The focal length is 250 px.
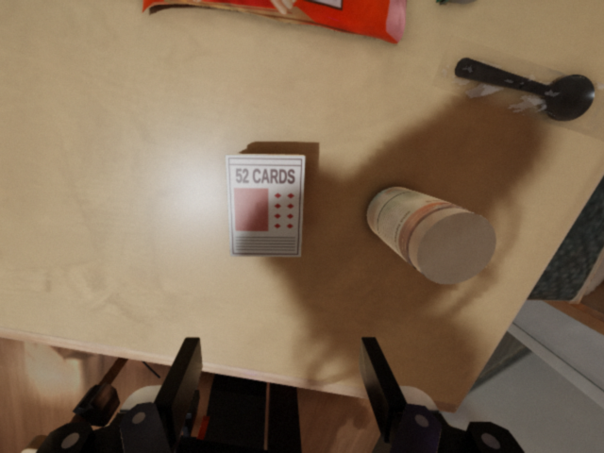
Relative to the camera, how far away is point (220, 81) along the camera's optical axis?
22.7 centimetres

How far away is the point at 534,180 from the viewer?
289 mm

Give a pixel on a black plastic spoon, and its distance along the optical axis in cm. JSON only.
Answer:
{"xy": [463, 64], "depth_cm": 24.2}

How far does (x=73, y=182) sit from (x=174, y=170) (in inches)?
4.22

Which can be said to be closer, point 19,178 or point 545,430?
point 19,178

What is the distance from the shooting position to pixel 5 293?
0.268m

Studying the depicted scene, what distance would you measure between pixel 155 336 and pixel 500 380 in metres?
1.745

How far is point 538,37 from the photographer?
0.246m

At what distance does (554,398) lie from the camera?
3.984ft

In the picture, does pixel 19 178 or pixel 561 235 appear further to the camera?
pixel 561 235

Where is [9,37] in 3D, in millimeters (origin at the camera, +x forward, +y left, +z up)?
(197, 259, 167)

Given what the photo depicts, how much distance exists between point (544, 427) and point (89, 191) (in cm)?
180.8

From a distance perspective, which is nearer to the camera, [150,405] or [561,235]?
[150,405]

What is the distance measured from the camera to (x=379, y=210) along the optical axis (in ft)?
0.814

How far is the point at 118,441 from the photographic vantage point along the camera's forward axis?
3.10 inches

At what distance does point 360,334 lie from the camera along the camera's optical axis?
33.3 cm

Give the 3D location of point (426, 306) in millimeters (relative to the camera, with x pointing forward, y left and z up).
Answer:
(328, -153, -100)

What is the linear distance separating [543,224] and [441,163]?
14.5 cm
